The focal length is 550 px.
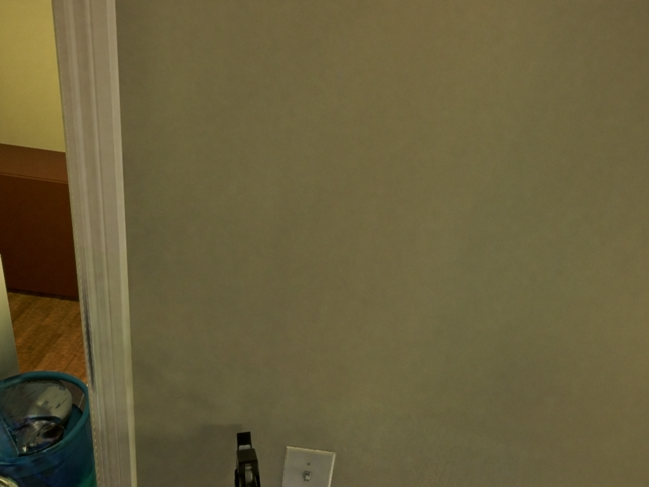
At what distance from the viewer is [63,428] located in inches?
83.54

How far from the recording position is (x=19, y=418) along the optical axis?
6.628 ft

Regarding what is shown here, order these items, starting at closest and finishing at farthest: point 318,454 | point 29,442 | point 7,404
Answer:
1. point 318,454
2. point 29,442
3. point 7,404

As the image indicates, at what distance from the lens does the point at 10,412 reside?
2.065 meters

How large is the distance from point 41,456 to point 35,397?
34.5cm

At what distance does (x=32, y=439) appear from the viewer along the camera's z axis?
1.968 meters

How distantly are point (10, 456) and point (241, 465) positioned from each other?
152.4 centimetres

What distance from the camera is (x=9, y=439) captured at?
1.932 meters

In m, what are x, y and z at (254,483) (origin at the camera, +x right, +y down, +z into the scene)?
(-0.095, 0.326, 0.751)

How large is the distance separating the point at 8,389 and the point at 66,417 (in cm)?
27.3

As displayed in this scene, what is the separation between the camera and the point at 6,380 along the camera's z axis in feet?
7.030

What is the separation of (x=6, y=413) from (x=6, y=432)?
0.119m

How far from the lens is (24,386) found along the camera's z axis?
218.5 centimetres

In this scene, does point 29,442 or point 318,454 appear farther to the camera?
point 29,442

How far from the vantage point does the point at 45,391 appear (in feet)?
7.136

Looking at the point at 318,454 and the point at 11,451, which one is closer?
the point at 318,454

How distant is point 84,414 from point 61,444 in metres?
0.145

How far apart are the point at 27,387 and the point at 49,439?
0.287 m

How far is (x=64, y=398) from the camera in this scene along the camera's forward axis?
2.153 meters

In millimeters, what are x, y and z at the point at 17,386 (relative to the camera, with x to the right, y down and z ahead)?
(-1213, 565, 2183)

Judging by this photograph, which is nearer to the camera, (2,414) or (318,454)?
(318,454)

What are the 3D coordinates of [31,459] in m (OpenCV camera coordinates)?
(-0.982, 0.723, 1.851)

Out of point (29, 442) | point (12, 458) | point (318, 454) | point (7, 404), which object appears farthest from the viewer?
point (7, 404)
